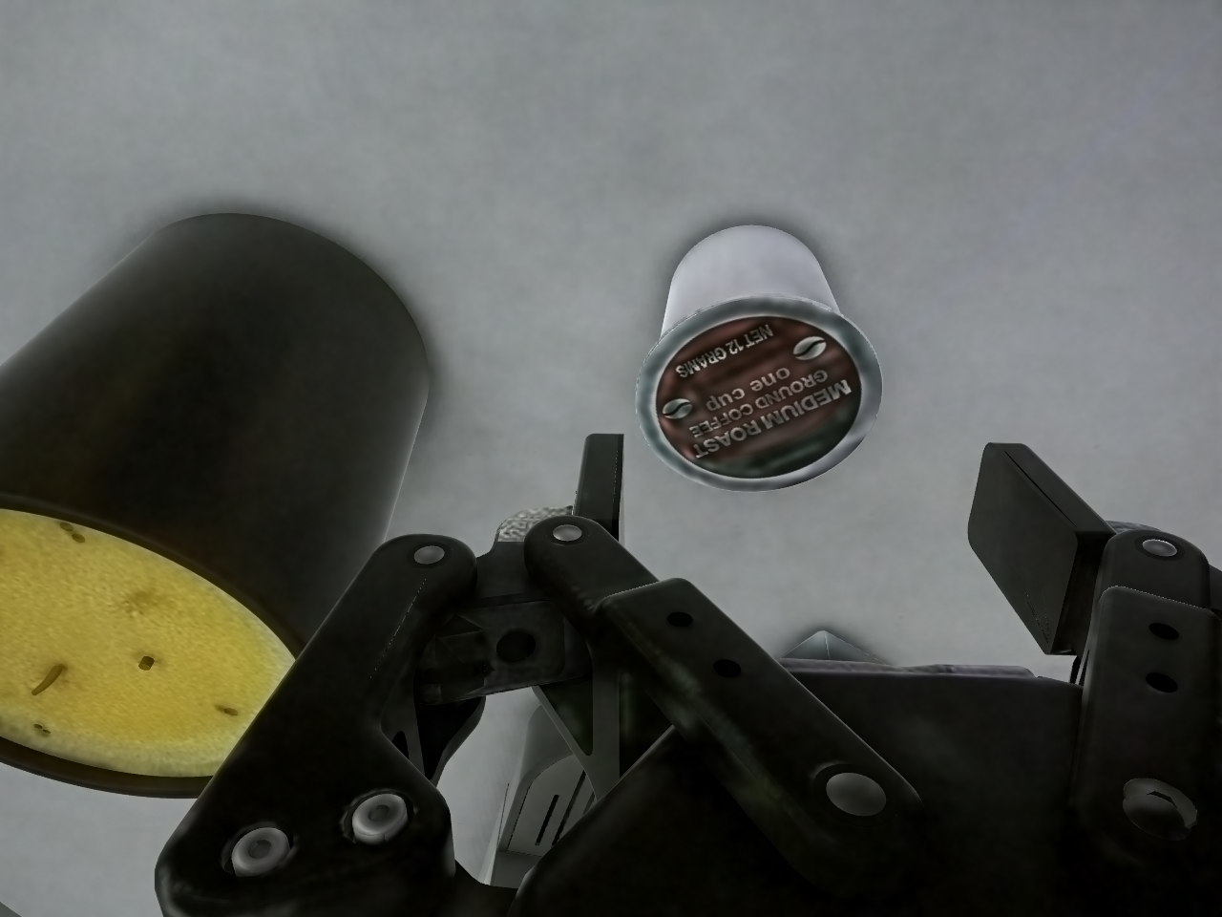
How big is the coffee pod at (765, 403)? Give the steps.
Physical size ≈ 5.7 cm
Endpoints: (677, 267), (814, 478)
Size in the image = √((814 − 677)² + (478 − 267)²) = 252 px
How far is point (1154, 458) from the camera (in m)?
0.236
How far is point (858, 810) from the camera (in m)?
0.069
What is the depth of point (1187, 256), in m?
0.197
